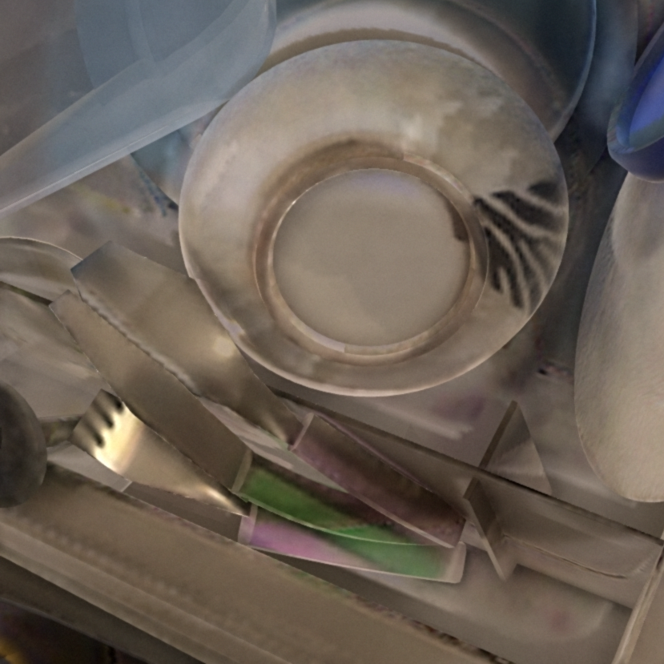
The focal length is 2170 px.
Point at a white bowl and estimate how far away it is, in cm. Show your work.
Pixel: (326, 255)
Edges: (275, 65), (477, 365)
Size in the image = √((477 - 275)² + (365 - 65)²) = 362 px
True size ≈ 11.6 cm
Depth = focal length · true size / size in the image = 2170 · 11.6 / 362 = 69.5 cm
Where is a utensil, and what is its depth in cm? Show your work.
Pixel: (183, 312)
Edges: (93, 252), (436, 543)
Size in the image = √((436 - 93)² + (543 - 252)²) = 450 px
True size ≈ 14.4 cm
Depth = focal length · true size / size in the image = 2170 · 14.4 / 450 = 69.4 cm
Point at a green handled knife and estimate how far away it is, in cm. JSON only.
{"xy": [141, 385], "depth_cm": 67.2}
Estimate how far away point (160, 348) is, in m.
0.679
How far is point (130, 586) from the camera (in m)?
0.673
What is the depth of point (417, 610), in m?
0.726
